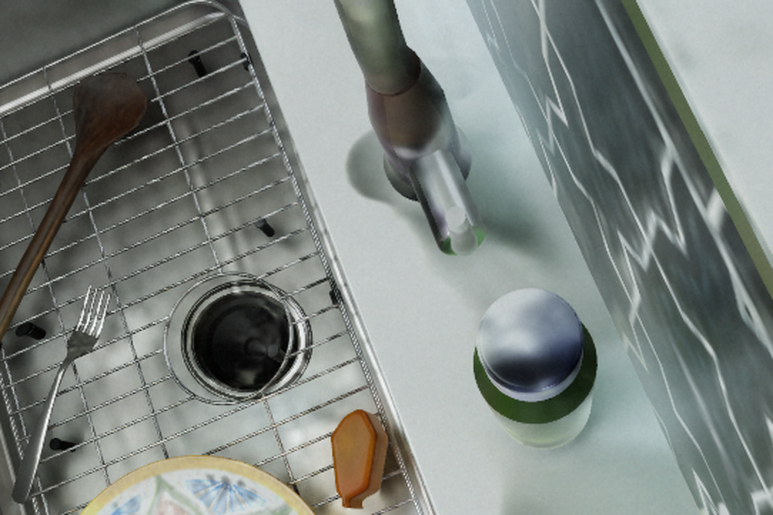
The real-world length of the orange block at (354, 450) comes to approximately 0.09 m.
